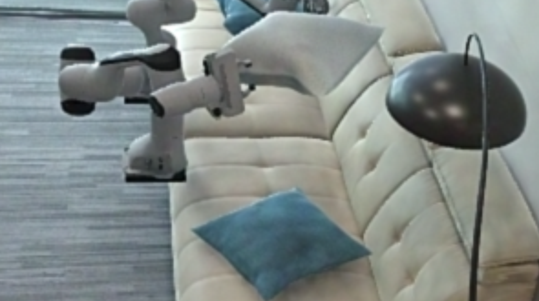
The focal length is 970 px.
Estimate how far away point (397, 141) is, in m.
3.381
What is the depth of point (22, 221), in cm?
371.7
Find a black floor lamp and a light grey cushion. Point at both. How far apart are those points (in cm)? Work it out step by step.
Black floor lamp: at (486, 119), depth ~ 195.2 cm
Light grey cushion: at (327, 53), depth ~ 281.6 cm
Gap in the image plane ~ 48.0 cm
Depth gap = 281.6 - 195.2 = 86.4 cm
Total distance = sqrt(gap in the image plane**2 + depth gap**2) = sqrt(48.0**2 + 86.4**2) = 98.8 cm
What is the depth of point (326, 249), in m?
3.105
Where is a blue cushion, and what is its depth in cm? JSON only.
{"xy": [278, 232], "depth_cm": 307.3}
